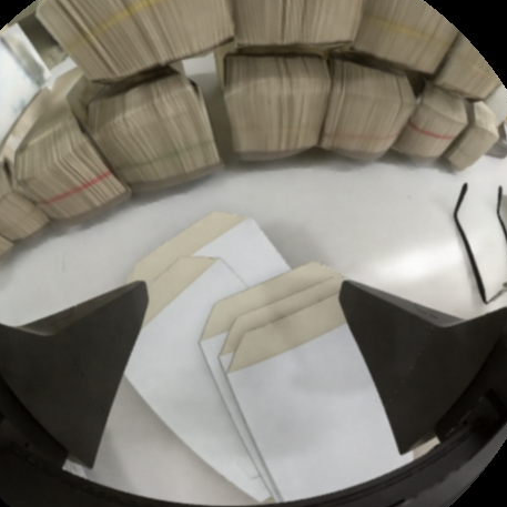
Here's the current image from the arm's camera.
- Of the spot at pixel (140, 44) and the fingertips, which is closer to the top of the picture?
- the spot at pixel (140, 44)
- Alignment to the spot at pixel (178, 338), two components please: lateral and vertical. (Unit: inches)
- left by 1.5 inches, down by 1.8 inches
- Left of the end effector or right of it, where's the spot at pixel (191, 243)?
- left
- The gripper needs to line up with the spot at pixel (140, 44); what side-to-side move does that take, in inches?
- left by 2.2 inches
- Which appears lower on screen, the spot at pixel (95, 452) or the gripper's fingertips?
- the spot at pixel (95, 452)
